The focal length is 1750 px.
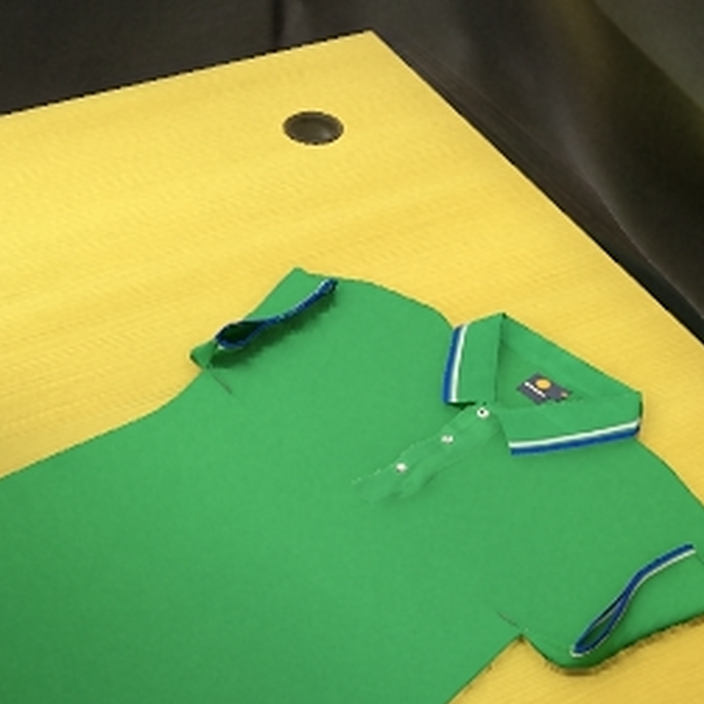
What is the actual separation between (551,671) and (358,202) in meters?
0.586

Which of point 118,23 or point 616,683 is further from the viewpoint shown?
point 118,23

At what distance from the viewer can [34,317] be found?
1.514 metres

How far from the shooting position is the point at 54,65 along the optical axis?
6.638 feet

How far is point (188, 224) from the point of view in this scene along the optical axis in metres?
1.626

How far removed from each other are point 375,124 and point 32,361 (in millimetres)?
481

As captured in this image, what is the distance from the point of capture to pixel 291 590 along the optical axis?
4.191 feet

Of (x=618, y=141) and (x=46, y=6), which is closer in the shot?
(x=618, y=141)

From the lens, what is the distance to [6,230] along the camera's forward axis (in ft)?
5.272

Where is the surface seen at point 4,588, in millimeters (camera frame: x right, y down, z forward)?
(-250, 170, 1270)

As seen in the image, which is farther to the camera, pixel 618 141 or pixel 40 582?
pixel 618 141

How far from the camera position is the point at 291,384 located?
1.454 meters

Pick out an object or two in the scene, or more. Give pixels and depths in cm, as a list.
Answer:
- green polo shirt (129,629): 124.3 cm

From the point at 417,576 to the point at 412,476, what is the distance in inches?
4.06

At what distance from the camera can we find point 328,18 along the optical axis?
6.784 ft

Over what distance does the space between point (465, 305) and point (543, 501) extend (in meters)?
0.254

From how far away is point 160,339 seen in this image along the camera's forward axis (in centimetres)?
149.8

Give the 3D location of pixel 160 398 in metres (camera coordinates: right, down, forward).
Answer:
(-0.156, 0.038, 1.440)
